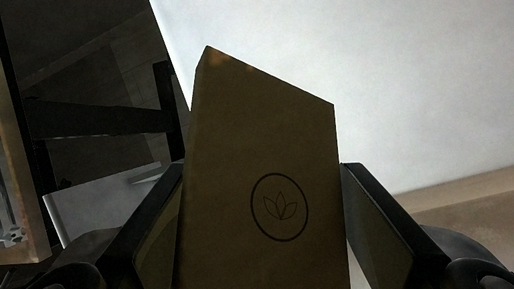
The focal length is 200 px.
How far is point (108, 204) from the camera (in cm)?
36.9
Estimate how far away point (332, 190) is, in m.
0.064
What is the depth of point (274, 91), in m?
0.063
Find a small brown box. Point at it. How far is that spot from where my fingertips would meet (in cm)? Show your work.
Where the fingertips would meet: at (264, 177), depth ~ 7.9 cm
Small brown box: at (280, 145), depth ~ 6.0 cm
Forward = object depth - fingertip depth = 6.0 - 7.9 = -1.9 cm
Right of the fingertips ~ 0.4 cm
Down from the fingertips ~ -1.2 cm
Total distance = sqrt(forward**2 + right**2 + down**2) = sqrt((-1.9)**2 + 0.4**2 + (-1.2)**2) = 2.3 cm
